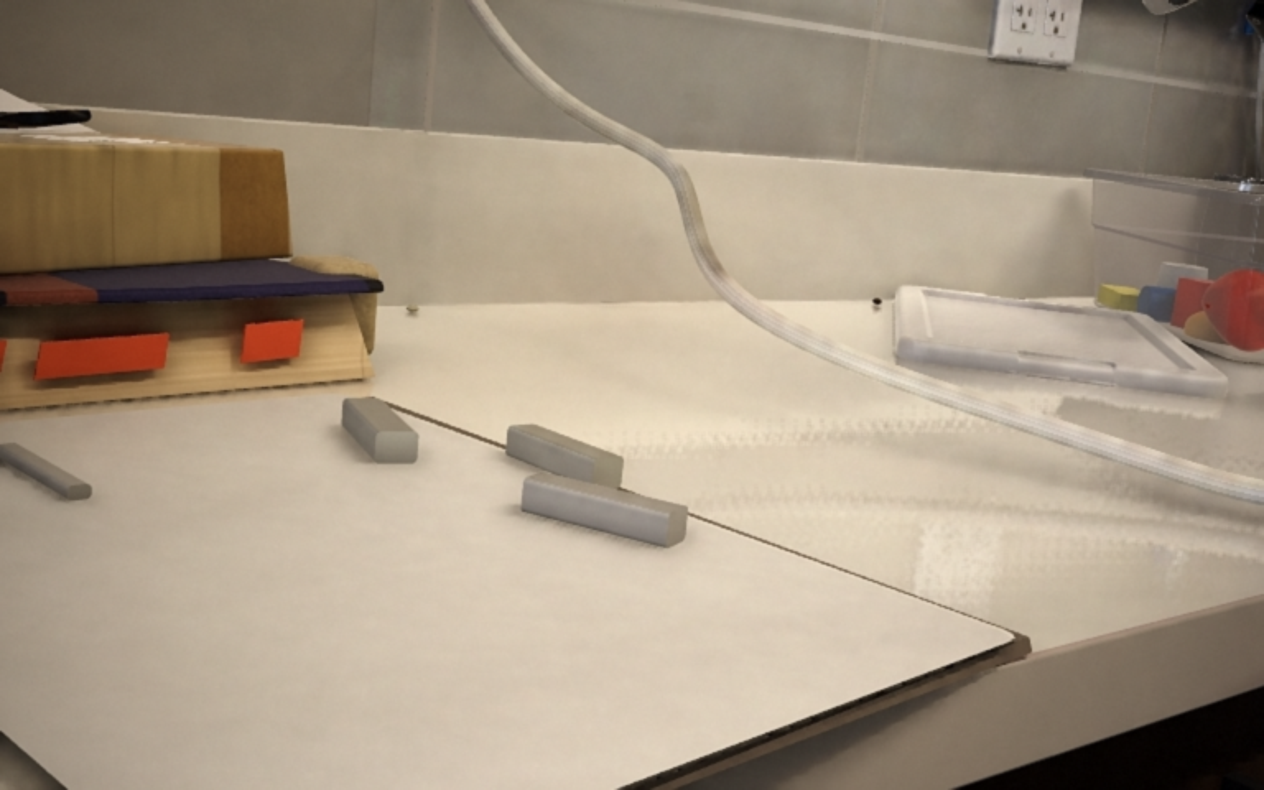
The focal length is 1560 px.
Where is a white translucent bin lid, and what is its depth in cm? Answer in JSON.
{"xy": [1031, 325], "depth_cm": 115.3}
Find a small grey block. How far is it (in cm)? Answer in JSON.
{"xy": [382, 427], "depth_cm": 56.9}
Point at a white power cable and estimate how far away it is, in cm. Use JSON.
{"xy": [603, 129], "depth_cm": 87.4}
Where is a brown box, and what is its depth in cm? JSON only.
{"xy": [152, 223], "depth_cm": 69.8}
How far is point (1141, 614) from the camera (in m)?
0.504
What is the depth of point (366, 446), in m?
0.574
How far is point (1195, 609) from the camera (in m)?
0.516
